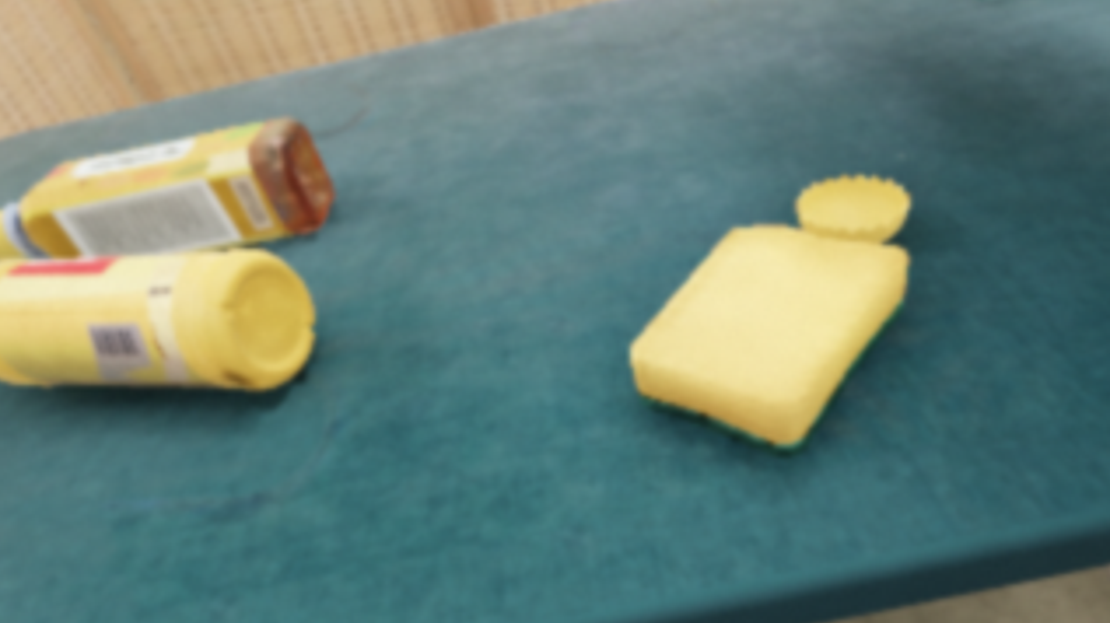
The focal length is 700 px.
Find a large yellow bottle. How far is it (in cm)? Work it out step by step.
Position in the image: (180, 334)
Edge pixels: (131, 256), (131, 384)
Apparent size = 384 - 256 = 128 px
Actual size: about 5.5 cm
Distance from the camera = focal length * actual size / apparent size = 700 * 5.5 / 128 = 30.1 cm
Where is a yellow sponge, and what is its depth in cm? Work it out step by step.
Position in the image: (800, 302)
Edge pixels: (695, 273), (849, 381)
Apparent size = sqrt((849 - 695)^2 + (381 - 273)^2) = 188 px
Actual size: about 7.5 cm
Distance from the camera = focal length * actual size / apparent size = 700 * 7.5 / 188 = 27.9 cm
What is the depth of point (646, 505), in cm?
23.4
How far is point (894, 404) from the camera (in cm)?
25.0
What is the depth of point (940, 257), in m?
0.309
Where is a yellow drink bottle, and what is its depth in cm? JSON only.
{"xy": [141, 194], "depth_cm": 40.0}
